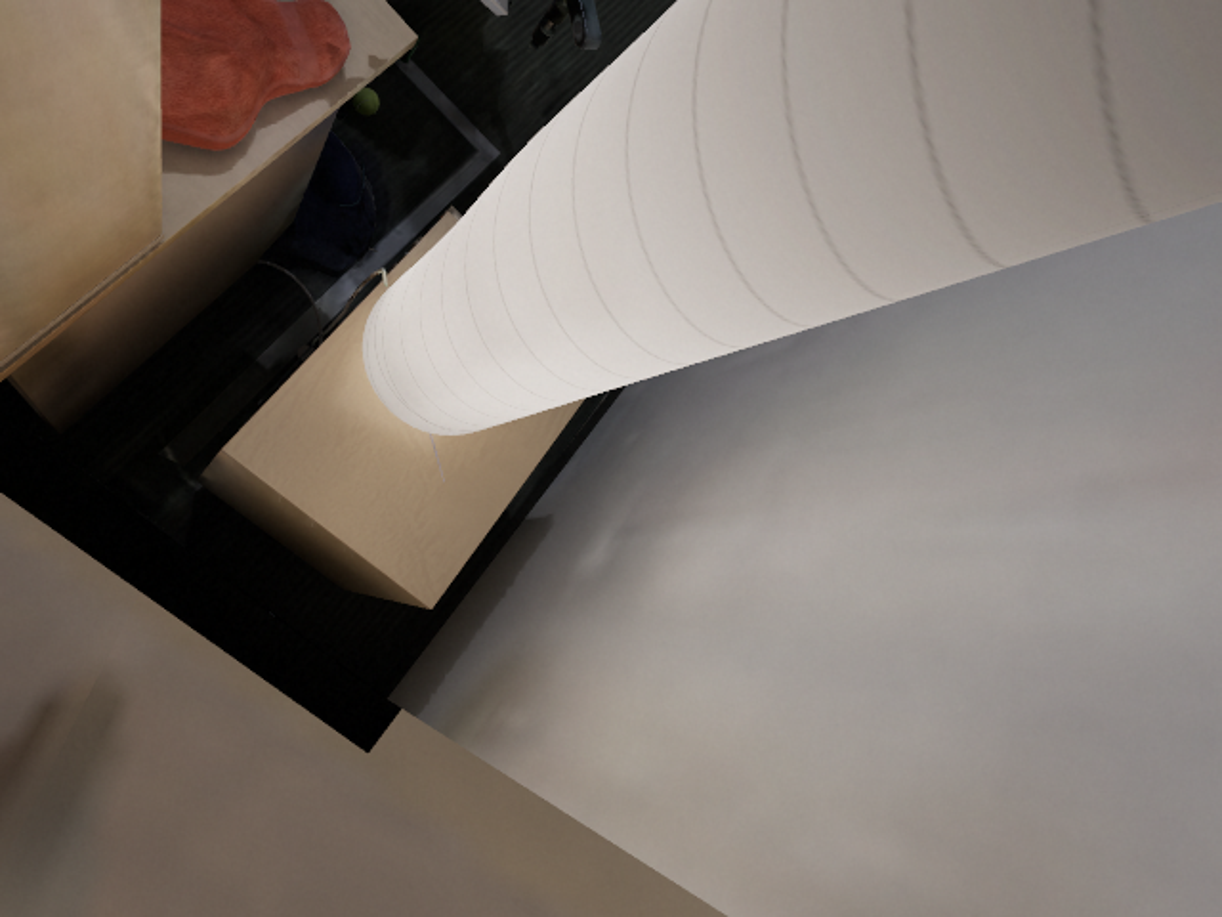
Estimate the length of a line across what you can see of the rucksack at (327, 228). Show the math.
Actual span ≈ 28.3 cm
Edges: (306, 267), (362, 164)
Span in the image = √((362 - 306)² + (267 - 164)²) = 117 px
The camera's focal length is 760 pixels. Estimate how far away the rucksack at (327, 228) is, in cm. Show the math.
Distance = focal length · actual span / span in the image = 760 · 28.3 / 117 = 183.8 cm
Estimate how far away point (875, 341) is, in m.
1.315
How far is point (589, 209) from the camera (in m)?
0.566
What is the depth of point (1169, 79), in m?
0.289
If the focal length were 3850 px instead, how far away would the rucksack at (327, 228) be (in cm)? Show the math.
Distance = focal length · actual span / span in the image = 3850 · 28.3 / 117 = 931.2 cm
